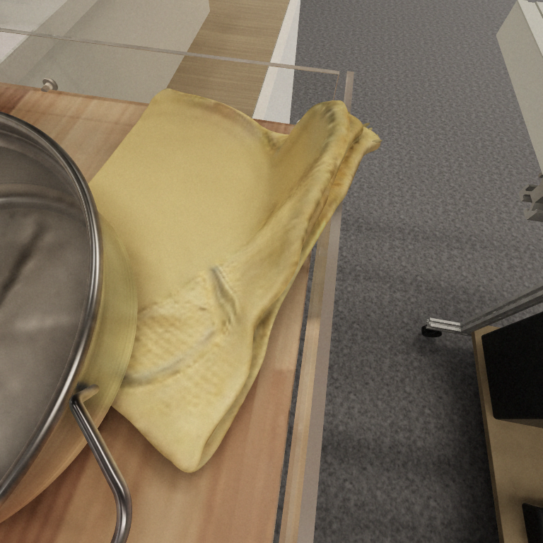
[INFO] measured depth of pixel (339, 416) (inches): 24.3
[INFO] the yellow cloth near (220, 208) depth (inches): 3.9
[INFO] deeper object, pixel (377, 68) vs pixel (14, 330): pixel (377, 68)
